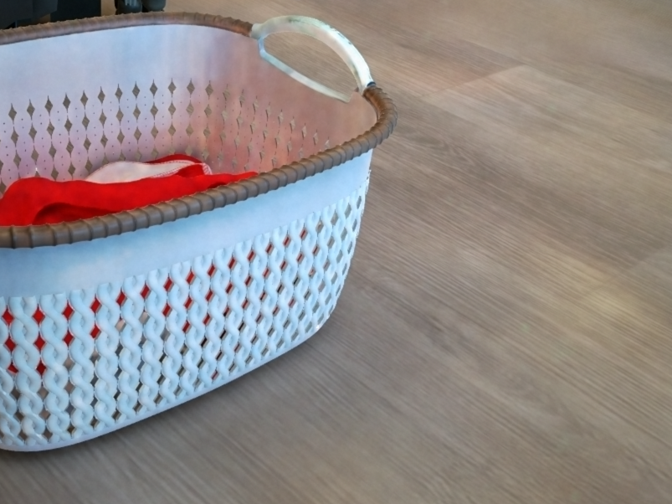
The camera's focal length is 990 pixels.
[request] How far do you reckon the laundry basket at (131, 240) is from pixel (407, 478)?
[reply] Approx. 19.8 cm
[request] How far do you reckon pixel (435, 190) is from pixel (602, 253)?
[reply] Approx. 14.5 cm
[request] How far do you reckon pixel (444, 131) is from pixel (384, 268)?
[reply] Approx. 25.6 cm
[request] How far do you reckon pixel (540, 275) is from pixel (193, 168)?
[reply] Approx. 26.0 cm
